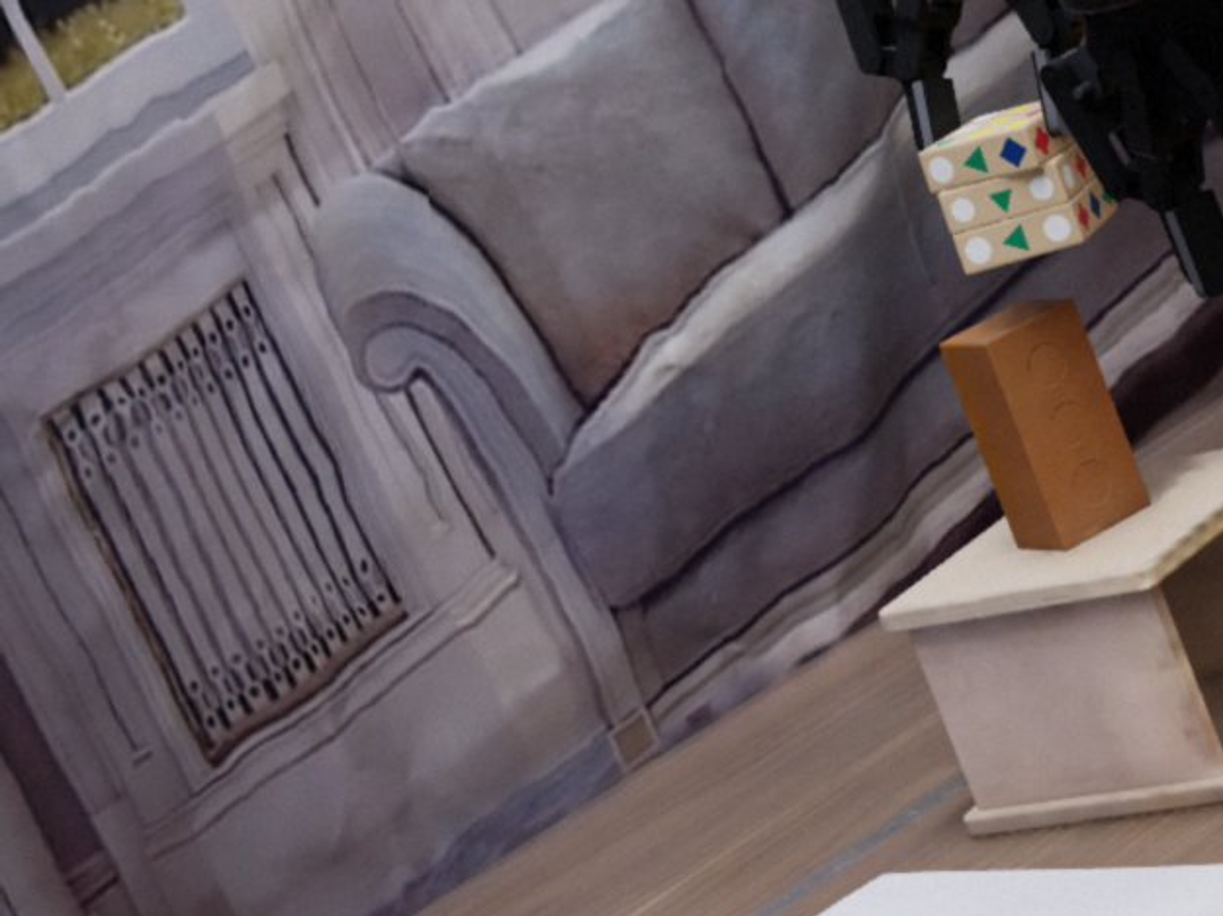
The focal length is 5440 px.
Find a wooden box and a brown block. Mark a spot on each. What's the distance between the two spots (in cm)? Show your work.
Wooden box: pixel (1071, 666), depth ~ 234.6 cm
Brown block: pixel (1055, 488), depth ~ 236.1 cm
Gap across the image ~ 7.7 cm
Depth gap = 236.1 - 234.6 = 1.5 cm
Total distance = sqrt(gap across the image**2 + depth gap**2) = sqrt(7.7**2 + 1.5**2) = 7.8 cm
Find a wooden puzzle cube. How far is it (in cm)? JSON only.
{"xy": [1004, 218], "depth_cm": 232.5}
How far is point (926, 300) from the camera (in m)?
2.896
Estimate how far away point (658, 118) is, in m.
2.740
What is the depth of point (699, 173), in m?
2.754
